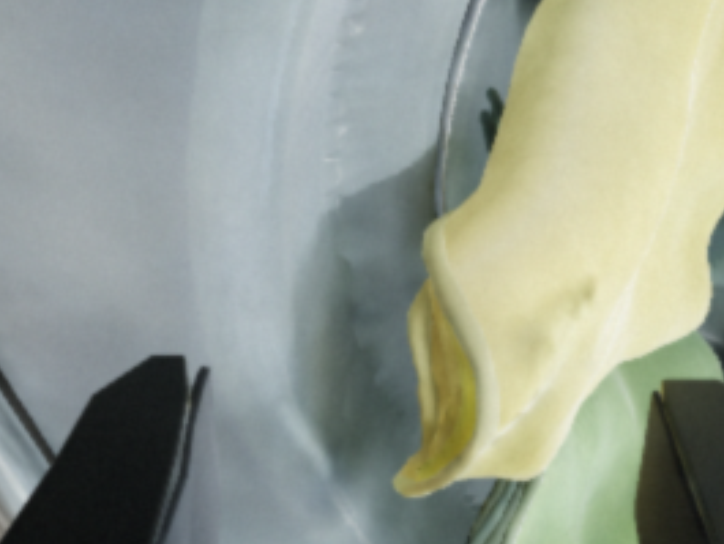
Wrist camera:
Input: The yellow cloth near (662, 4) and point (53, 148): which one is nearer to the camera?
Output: point (53, 148)
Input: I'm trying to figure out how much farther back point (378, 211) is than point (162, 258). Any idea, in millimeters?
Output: 24
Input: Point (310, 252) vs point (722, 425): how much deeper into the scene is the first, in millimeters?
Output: 40
